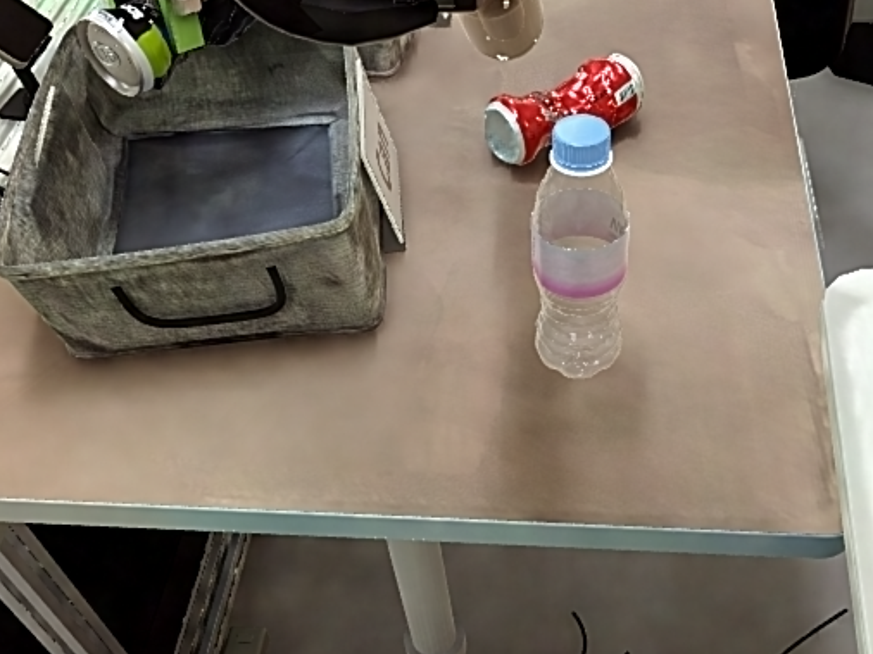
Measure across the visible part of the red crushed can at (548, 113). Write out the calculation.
Real size ≈ 13.3 cm
Opposite edges: (486, 139), (641, 77)
Size in pixels = √((641 - 486)² + (139 - 77)²) = 167 px
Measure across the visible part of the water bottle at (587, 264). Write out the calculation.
Real size ≈ 5.5 cm
Opposite edges: (533, 264), (628, 264)
Size in pixels = 628 - 533 = 95 px
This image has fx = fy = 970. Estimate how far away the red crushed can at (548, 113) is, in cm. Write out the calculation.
Depth = focal length × real size / size in pixels = 970 × 13.3 / 167 = 77.3 cm
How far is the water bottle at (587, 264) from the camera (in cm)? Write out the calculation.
Depth = focal length × real size / size in pixels = 970 × 5.5 / 95 = 56.2 cm
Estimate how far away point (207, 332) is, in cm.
63.5
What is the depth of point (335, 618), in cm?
147.5
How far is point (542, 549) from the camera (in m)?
1.552
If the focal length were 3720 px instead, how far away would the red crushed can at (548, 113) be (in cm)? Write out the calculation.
Depth = focal length × real size / size in pixels = 3720 × 13.3 / 167 = 296.3 cm
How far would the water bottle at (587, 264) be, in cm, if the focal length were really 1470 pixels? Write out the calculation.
Depth = focal length × real size / size in pixels = 1470 × 5.5 / 95 = 85.1 cm
